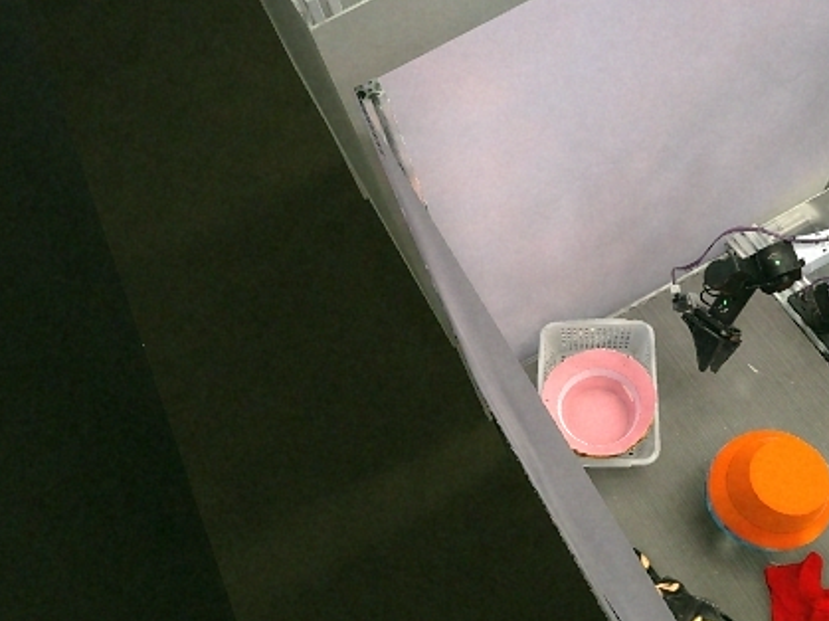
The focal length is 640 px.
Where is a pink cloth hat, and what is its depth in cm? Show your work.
Pixel: (586, 408)
Endpoints: (575, 356), (631, 444)
Size in the image = √((631 − 575)² + (444 − 356)²) = 104 px
Physical size ≈ 23.1 cm
Depth = focal length × physical size ÷ size in the image = 640 × 23.1 ÷ 104 = 142.2 cm
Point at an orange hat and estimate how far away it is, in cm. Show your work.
Pixel: (788, 493)
Endpoints: (771, 431), (771, 549)
Size in the image = 549 − 431 = 118 px
Physical size ≈ 22.9 cm
Depth = focal length × physical size ÷ size in the image = 640 × 22.9 ÷ 118 = 124.2 cm
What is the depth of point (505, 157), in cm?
100.4
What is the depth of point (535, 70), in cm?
88.7
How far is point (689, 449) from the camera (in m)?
1.478
